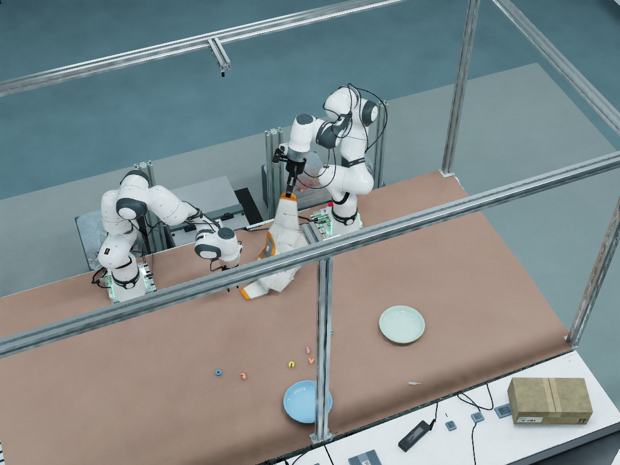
**Give an estimate of the distance between the green plate located at (412, 323) and the carton located at (573, 409).**
Around 2.5 feet.

**the depth at the carton located at (573, 409)?**
Around 11.7 feet.

**Find the distance between the green plate located at (412, 323) and the camera.**
Around 13.0 feet.

**Camera-to-black box located at (421, 432) range?**
Around 11.8 feet.

**Tell me the distance from the viewpoint to pixel (260, 307).**
Around 13.2 feet.

**What's the camera's distance to pixel (145, 364)?**
Around 12.6 feet.

**Estimate the camera's range to pixel (97, 180).**
Around 18.4 feet.

**Work out how far pixel (352, 338) is from the camera's viewpoint.**
Around 12.9 feet.

